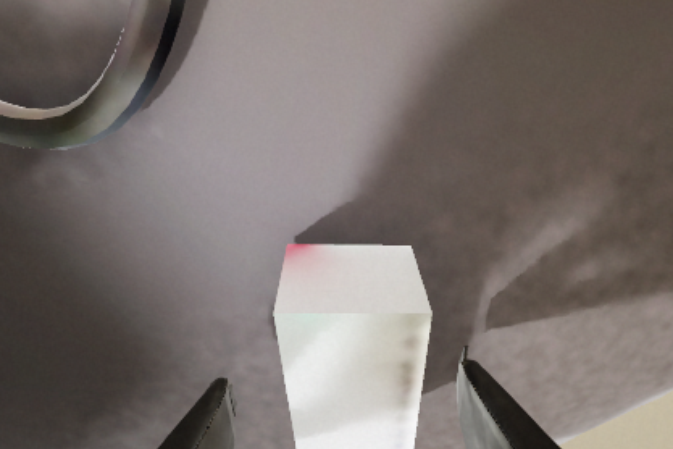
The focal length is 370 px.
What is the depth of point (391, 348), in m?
0.08
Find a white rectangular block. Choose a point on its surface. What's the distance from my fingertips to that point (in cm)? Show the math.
Where the fingertips would meet: at (346, 384), depth ≈ 9.6 cm
White rectangular block: at (342, 415), depth ≈ 8.6 cm
Forward = object depth - fingertip depth = 8.6 - 9.6 = -1.0 cm
Right of the fingertips ≈ -0.1 cm
Down from the fingertips ≈ 0.2 cm
Total distance = √(forward² + right² + down²) = √((-1.0)² + (-0.1)² + 0.2²) = 1.0 cm
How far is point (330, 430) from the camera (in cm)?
8.8
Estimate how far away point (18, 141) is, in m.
0.07
